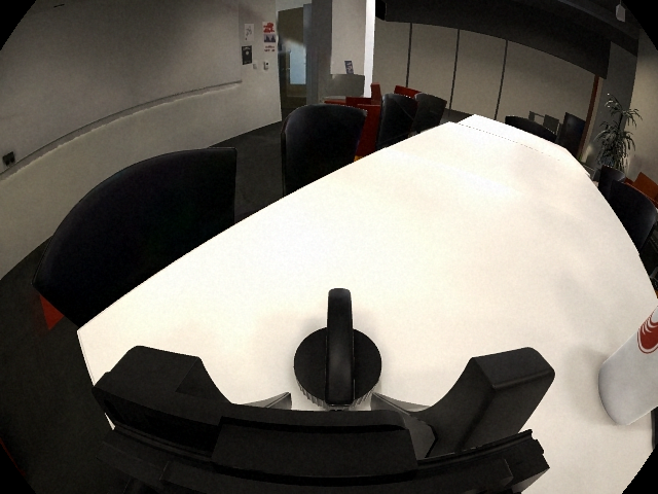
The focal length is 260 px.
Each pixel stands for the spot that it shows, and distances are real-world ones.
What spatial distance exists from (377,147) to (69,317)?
1.445 meters

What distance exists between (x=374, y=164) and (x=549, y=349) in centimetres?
49.5

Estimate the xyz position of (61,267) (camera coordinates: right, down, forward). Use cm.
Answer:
(-40.7, 3.0, 25.2)

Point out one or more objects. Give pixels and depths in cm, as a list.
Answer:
- black bottle lid [324,359]: 19.1 cm

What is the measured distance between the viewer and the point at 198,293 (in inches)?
10.54

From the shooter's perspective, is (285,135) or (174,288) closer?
(174,288)

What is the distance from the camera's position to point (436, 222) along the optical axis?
1.256 ft

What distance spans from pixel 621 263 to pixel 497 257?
36.2cm

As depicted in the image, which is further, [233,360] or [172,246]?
[172,246]

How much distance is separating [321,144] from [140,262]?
68.6cm

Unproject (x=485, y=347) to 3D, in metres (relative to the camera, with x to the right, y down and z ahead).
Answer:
(0.153, 0.098, 0.213)

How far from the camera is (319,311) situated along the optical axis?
25.5 cm

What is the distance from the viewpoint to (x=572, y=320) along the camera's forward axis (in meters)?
0.221

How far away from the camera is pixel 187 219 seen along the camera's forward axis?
52.6 cm

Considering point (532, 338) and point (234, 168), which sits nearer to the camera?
point (532, 338)

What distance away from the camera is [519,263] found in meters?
0.306

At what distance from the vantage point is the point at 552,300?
251mm

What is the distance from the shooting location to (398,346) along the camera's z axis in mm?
222
